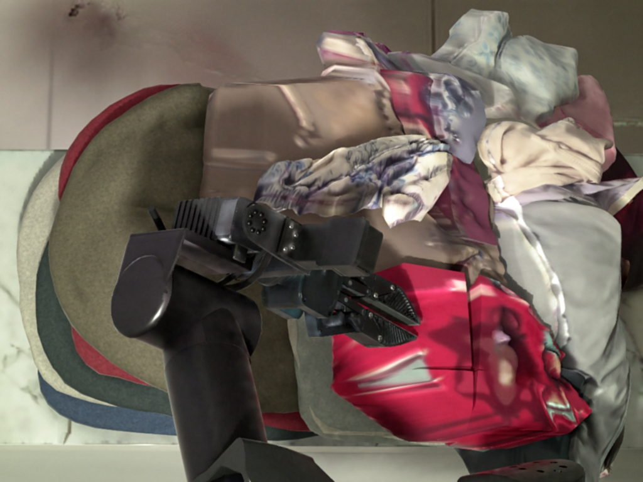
In the real scene, the printed cloth at (324, 188) and pixel (389, 297) are separated by 0.15 m, point to point.
The camera is separated from the cream garment at (513, 147) by 2.61 m.
The range from the camera to pixel (383, 193) is 2.54 m.
A string stretched from the cream garment at (513, 147) to pixel (383, 193) would measure 0.16 m.
